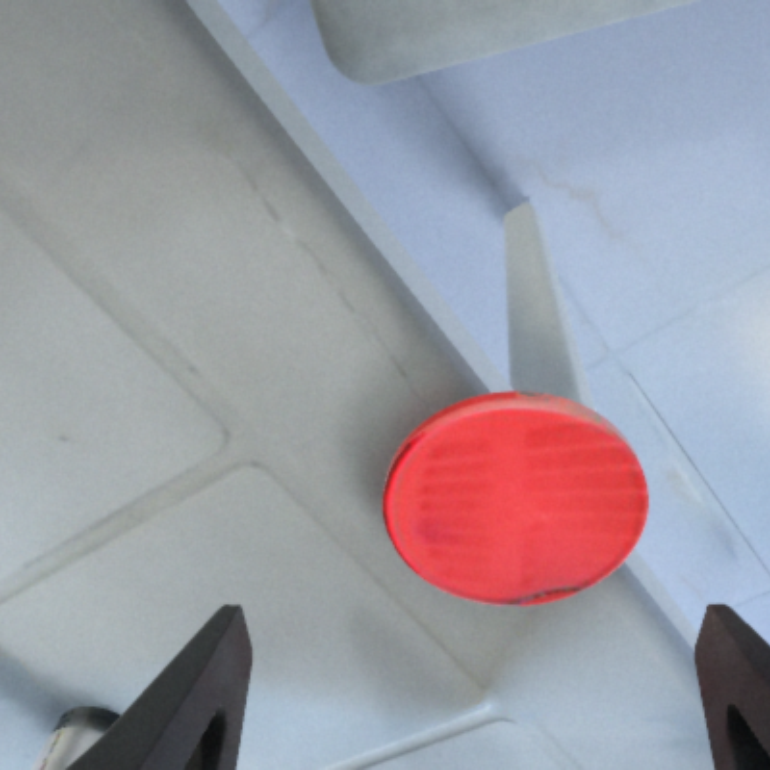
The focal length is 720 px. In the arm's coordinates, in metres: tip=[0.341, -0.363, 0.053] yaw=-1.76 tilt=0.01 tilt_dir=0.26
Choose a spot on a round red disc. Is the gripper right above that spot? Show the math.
Round red disc: pixel (509, 493)
Spot straight below the gripper: (471, 536)
Error right in the picture: about 0.007 m
Error up in the picture: about 0.012 m
Picture right, in the arm's axes = (cos(yaw), sin(yaw)) = (cos(-1.76), sin(-1.76)) = (-0.188, -0.982)
Picture up, in the arm's axes = (-sin(yaw), cos(yaw)) = (0.982, -0.188)
Move = error right * picture right + error up * picture up = 0.007 * (-0.188, -0.982) + 0.012 * (0.982, -0.188) = (0.010, -0.009) m
Goal = tip + move = (0.341, -0.363) + (0.010, -0.009) = (0.351, -0.372) m
Length of the move = sqrt(0.010^2 + (-0.009)^2) = 0.013 m
Lined up (within 0.02 m)? 0.013 < 0.02, so yes
